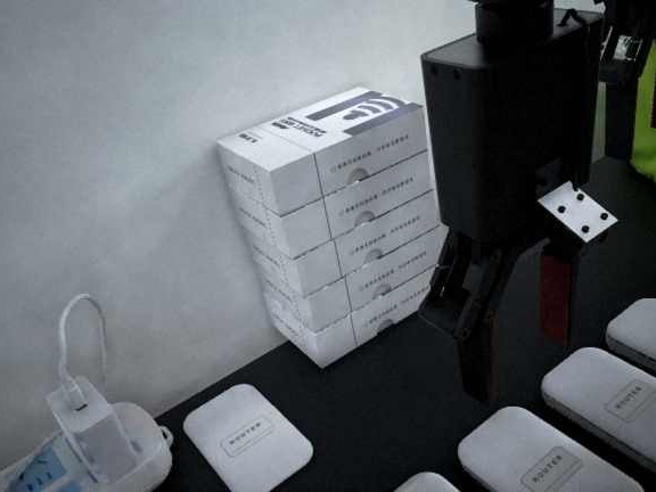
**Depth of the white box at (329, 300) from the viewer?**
50.7 centimetres.

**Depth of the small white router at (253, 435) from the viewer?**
47.8 centimetres.

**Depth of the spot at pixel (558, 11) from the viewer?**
33.1 centimetres.

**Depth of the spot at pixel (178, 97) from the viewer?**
46.9 centimetres.

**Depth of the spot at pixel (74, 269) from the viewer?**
47.1 centimetres.

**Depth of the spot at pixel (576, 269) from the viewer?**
40.4 centimetres.

